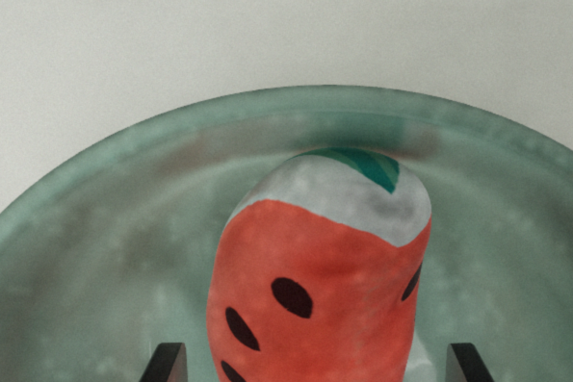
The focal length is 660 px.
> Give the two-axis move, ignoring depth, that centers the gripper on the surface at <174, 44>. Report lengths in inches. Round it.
left 2 inches, then up 3 inches
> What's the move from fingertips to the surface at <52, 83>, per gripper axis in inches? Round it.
left 3 inches, then up 3 inches, then forward 1 inch
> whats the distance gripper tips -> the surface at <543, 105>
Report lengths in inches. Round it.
approx. 4 inches
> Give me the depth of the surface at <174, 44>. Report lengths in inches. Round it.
approx. 7 inches
